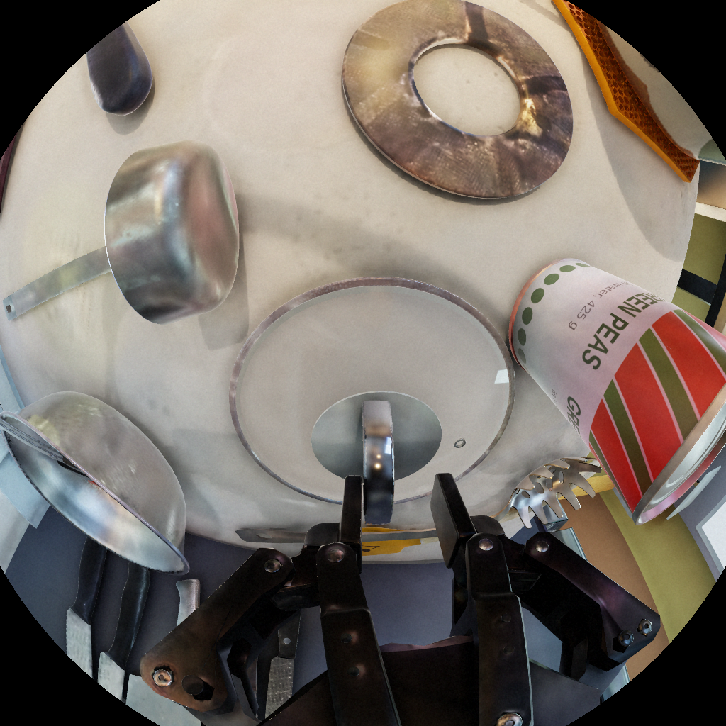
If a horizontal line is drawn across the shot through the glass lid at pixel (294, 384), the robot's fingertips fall below it.
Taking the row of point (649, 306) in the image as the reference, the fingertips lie below it.
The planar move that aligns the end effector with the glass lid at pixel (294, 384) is 4.8 centimetres to the left and 3.9 centimetres up.
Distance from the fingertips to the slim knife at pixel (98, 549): 35.8 centimetres.
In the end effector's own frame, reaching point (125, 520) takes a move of 26.5 centimetres to the left, 12.5 centimetres down and 4.3 centimetres forward.
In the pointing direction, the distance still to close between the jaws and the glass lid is 3.0 centimetres.
